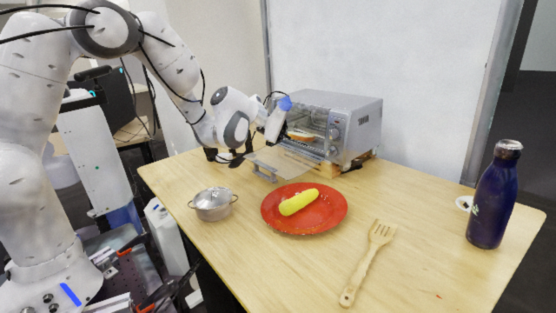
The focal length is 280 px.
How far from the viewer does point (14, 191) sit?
18.06 inches

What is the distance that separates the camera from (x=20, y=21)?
481 mm

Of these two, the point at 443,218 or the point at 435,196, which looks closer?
the point at 443,218

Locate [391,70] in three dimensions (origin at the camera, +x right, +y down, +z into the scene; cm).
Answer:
(41.7, -31.5, 102.6)

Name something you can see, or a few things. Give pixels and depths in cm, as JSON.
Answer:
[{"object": "wooden spatula", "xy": [346, 303], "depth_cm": 54.5}, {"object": "bread slice", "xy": [311, 137], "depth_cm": 110.2}, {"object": "red plate", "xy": [326, 203], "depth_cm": 86.2}, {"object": "silver metal pot", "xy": [209, 216], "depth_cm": 81.1}, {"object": "dark blue bottle", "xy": [481, 220], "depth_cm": 62.0}, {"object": "yellow corn", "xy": [283, 208], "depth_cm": 80.3}]

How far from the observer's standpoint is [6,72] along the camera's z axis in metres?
0.477

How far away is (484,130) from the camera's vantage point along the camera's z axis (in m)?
0.839

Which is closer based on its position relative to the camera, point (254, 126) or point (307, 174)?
point (254, 126)

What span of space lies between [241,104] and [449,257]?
653 millimetres

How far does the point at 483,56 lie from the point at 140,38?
0.908 metres

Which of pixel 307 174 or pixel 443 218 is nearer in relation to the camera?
pixel 443 218

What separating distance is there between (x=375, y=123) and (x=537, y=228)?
0.512m

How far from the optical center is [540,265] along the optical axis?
157.7cm

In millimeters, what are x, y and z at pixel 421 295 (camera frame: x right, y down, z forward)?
(288, 278, 559)

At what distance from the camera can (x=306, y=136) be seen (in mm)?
1112

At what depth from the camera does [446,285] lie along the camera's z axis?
22.58 inches

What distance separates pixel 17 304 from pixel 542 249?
240.7cm

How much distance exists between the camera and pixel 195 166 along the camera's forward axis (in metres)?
1.189
